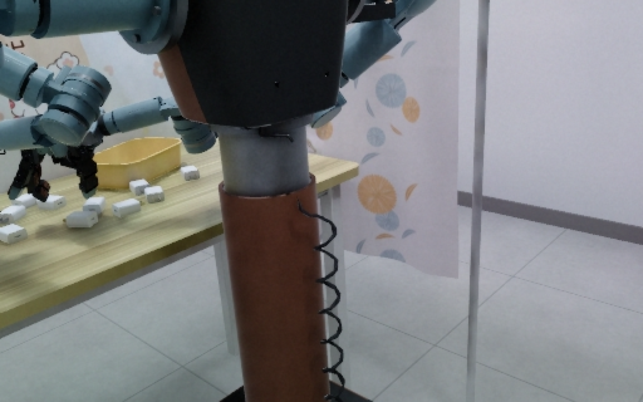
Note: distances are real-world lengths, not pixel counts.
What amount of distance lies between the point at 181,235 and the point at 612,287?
182.7cm

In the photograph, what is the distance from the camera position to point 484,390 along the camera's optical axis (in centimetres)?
171.2

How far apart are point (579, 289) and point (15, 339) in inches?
84.25

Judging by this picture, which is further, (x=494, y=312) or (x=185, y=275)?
(x=185, y=275)

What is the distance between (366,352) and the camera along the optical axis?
1.923m

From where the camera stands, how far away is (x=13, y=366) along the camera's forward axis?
197.3 centimetres

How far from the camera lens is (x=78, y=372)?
1917 millimetres

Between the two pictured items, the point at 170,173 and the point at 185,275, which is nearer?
the point at 170,173

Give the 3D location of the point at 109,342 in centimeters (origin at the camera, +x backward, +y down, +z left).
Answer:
(-207.5, 51.1, 76.5)

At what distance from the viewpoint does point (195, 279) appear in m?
2.495

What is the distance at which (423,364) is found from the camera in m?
1.842

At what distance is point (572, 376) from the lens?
1.746 meters

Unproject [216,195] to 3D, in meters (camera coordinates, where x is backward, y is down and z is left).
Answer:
(-1.258, -0.012, 0.230)

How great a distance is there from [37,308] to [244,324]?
0.316 metres

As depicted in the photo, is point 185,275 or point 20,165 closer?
point 20,165

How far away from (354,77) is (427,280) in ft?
4.625

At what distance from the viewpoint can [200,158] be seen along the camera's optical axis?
1.548 metres
